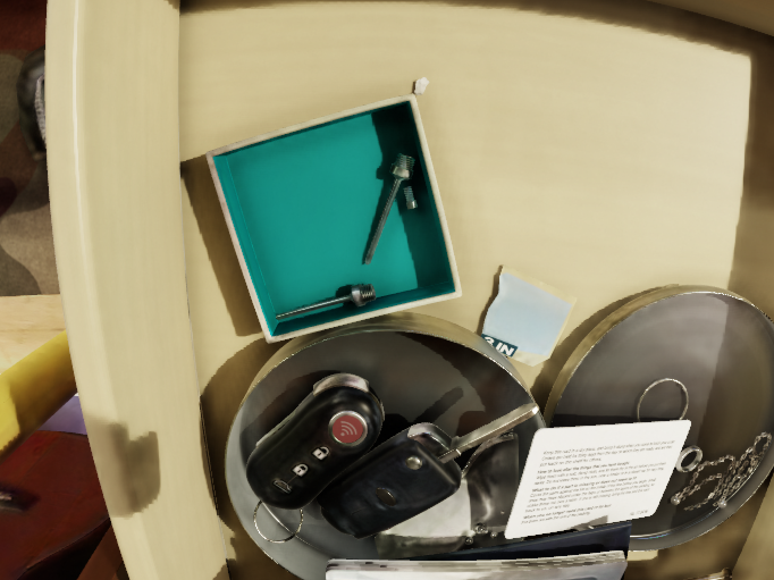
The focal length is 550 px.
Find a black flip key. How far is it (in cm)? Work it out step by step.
Position in the image: (405, 457)
Endpoints: (409, 426), (451, 495)
Span in the image = √((451 - 409)² + (495 - 426)²) = 81 px
Real span ≈ 3.2 cm
Depth = focal length · real span / span in the image = 550 · 3.2 / 81 = 21.7 cm
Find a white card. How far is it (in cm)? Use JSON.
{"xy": [568, 459], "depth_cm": 20.7}
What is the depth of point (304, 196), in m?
0.190
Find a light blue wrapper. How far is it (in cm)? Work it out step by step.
Position in the image: (535, 320)
Endpoints: (506, 356), (541, 281)
Span in the image = √((541 - 506)² + (356 - 281)²) = 83 px
Real span ≈ 3.2 cm
Depth = focal length · real span / span in the image = 550 · 3.2 / 83 = 21.2 cm
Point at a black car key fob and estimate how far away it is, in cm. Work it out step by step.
Position in the image: (331, 440)
Endpoints: (275, 425), (335, 477)
Span in the image = √((335 - 275)² + (477 - 425)²) = 79 px
Real span ≈ 3.1 cm
Depth = focal length · real span / span in the image = 550 · 3.1 / 79 = 21.6 cm
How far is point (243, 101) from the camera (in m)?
0.178
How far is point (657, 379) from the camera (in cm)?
21.9
